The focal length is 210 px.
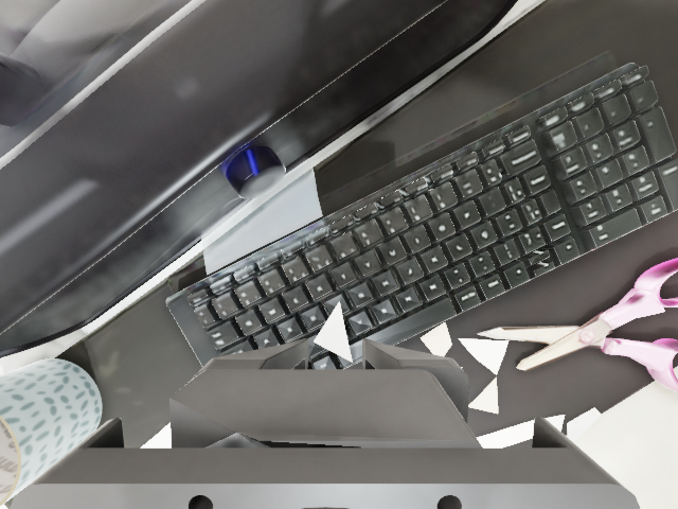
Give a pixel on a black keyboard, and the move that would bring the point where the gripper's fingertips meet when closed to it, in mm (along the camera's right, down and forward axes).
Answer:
(285,293), offset (-34, -34, 9)

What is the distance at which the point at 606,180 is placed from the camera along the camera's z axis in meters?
0.141

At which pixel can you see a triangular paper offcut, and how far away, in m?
[486, 396], 0.165 m

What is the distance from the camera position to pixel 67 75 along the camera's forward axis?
0.145m

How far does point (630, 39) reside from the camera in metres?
0.154

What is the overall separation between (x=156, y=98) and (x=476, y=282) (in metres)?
0.209

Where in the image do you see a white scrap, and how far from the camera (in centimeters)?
(580, 427), 16.5 centimeters

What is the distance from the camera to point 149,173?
0.102 m

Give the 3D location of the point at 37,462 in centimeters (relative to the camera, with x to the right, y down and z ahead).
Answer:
(-19.3, 13.4, 13.7)

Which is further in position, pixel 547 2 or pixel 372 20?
pixel 547 2

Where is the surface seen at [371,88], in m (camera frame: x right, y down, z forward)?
(0.020, -0.104, 0.134)

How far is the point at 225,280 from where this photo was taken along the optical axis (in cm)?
14.6

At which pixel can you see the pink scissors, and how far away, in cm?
(644,298), 15.1 cm

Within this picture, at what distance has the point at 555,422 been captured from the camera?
0.541 feet

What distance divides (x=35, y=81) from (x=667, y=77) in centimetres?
44.1

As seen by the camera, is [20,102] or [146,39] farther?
[20,102]

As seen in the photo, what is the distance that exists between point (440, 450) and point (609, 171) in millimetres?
210

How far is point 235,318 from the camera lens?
0.487 ft

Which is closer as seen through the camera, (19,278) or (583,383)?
(19,278)

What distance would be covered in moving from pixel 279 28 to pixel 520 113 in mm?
172

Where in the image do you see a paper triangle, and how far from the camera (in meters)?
[337,340], 0.149 meters

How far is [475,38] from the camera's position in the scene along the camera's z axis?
6.02 inches

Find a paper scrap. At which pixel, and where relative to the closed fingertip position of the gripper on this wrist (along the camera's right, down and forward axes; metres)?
(492, 354), offset (0.119, 0.016, 0.026)
